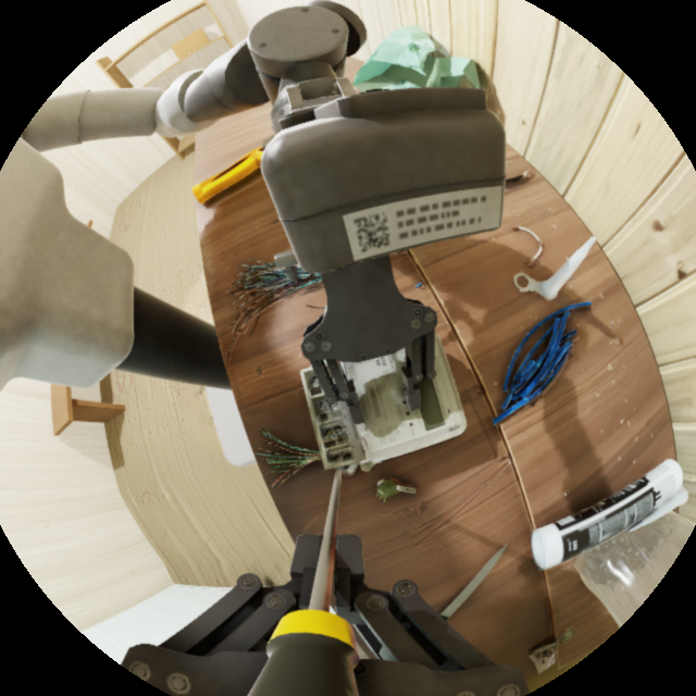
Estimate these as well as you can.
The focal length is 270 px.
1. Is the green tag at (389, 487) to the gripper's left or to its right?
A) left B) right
B
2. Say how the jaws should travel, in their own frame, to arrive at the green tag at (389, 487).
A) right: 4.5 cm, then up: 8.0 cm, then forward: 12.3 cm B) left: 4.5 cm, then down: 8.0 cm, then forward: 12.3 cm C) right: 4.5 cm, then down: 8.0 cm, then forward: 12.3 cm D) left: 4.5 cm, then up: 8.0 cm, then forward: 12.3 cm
C
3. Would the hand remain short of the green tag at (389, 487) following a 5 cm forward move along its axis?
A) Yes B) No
A
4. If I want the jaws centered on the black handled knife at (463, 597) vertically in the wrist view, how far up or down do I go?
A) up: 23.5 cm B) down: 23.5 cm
B
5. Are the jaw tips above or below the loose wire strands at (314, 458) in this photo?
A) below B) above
A
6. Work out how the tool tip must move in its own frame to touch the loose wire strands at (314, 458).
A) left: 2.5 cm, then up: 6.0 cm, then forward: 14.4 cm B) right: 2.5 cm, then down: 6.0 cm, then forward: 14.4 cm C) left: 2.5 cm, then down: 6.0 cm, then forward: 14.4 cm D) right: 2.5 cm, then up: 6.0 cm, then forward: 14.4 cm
C
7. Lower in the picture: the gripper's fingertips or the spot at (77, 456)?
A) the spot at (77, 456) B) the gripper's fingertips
B
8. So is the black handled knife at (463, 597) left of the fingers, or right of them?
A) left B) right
B
